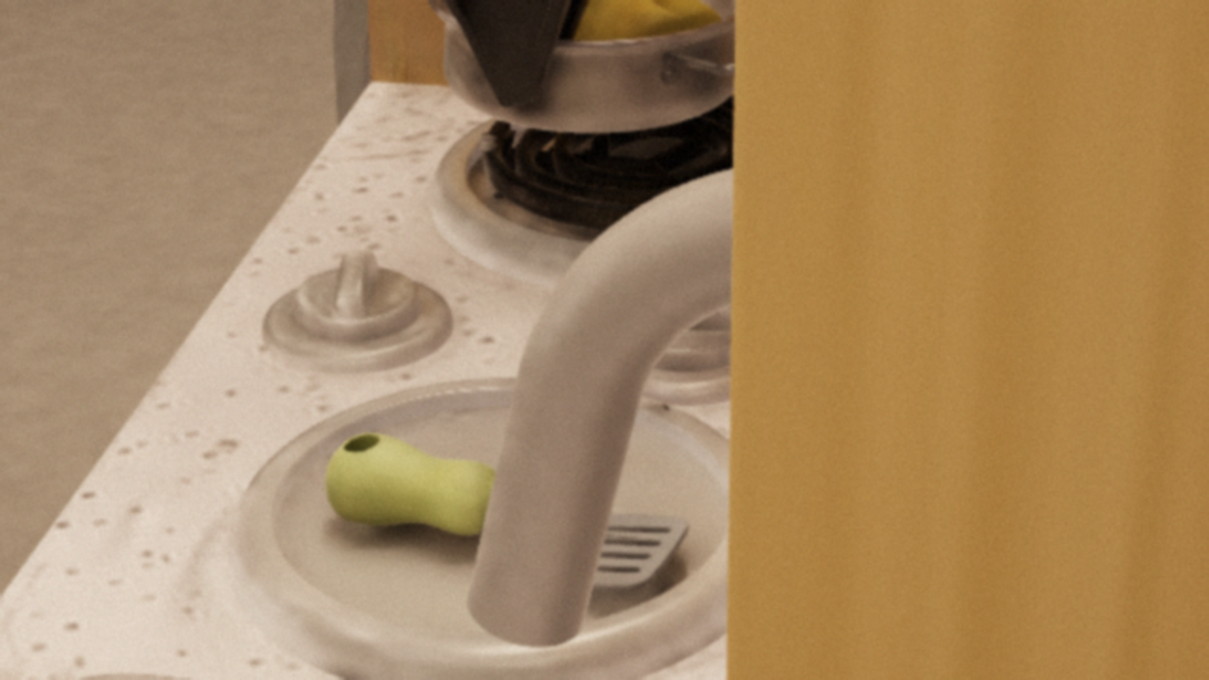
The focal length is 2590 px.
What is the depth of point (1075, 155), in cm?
12.9
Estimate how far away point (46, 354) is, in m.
2.025
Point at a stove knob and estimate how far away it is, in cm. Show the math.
Pixel: (361, 306)
Edge pixels: (294, 294), (418, 294)
Size in the image = 418 - 294 = 124 px
True size: about 3.5 cm
Distance from the camera = focal length * true size / size in the image = 2590 * 3.5 / 124 = 73.1 cm
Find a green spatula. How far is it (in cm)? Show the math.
Pixel: (365, 463)
Edge pixels: (399, 523), (416, 447)
Size in the image = sqrt((416 - 399)^2 + (523 - 447)^2) = 78 px
True size: about 1.9 cm
Distance from the camera = focal length * true size / size in the image = 2590 * 1.9 / 78 = 63.1 cm
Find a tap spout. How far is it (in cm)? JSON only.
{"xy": [543, 476], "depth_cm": 38.2}
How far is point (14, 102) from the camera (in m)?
2.470
